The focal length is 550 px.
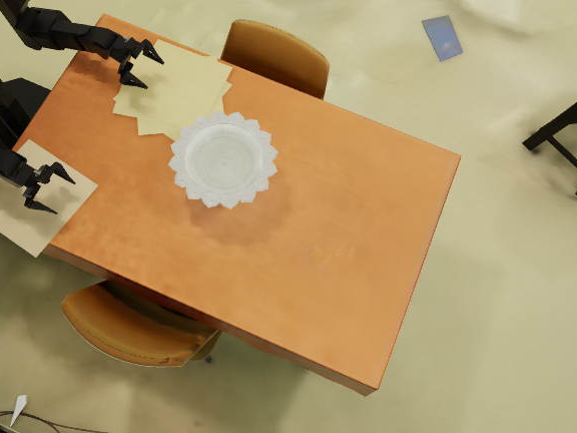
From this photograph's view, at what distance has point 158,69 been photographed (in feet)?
6.076

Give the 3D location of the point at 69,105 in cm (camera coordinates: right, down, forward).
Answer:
(-71.3, -36.1, 179.0)

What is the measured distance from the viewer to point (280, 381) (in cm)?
225.8

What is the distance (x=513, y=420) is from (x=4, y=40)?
2.933 m

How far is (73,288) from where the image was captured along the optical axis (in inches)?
91.80

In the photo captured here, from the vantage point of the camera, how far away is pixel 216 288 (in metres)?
1.615

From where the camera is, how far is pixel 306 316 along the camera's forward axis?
1.604 m

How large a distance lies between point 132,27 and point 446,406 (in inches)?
74.77

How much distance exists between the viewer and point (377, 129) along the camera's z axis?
6.022 ft

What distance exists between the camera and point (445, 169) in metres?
1.800

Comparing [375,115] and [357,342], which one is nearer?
[357,342]

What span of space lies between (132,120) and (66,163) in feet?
0.813

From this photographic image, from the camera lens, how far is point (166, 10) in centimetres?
285.9

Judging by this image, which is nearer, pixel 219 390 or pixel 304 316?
pixel 304 316

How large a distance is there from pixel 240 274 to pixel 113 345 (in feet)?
1.329

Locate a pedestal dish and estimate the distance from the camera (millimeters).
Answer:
(211, 157), 1618 millimeters

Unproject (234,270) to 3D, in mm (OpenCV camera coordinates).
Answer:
(-159, 159, 1638)

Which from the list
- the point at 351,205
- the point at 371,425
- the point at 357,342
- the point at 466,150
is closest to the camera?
the point at 357,342
